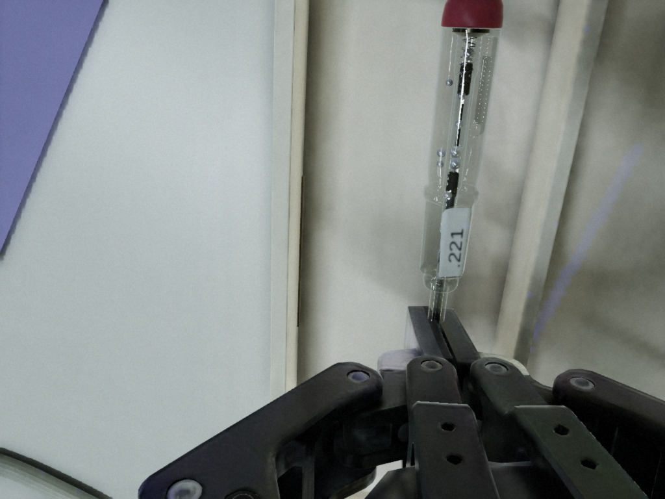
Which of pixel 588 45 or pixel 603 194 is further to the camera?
pixel 603 194

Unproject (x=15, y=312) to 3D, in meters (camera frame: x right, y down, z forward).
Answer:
(-0.129, 0.025, 0.211)

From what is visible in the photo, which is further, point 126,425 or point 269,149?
point 126,425

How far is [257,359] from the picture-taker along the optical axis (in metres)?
0.218

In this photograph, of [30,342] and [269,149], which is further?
[30,342]

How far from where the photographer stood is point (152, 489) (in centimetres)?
8.5

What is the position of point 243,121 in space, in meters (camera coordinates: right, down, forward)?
(-0.031, -0.045, 0.182)

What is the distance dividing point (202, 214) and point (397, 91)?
0.275ft

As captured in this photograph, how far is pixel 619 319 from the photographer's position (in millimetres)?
208

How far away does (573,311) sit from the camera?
0.207 m

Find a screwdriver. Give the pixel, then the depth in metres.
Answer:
(451, 205), 0.137 metres

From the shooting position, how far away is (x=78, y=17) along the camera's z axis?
168 mm

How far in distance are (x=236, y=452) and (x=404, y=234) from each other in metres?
0.119

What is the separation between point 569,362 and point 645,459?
0.346 feet

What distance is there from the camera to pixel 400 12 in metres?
0.168

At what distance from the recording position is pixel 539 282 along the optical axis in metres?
0.175

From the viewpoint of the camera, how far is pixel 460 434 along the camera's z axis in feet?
0.308

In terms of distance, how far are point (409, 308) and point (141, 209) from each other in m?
0.106
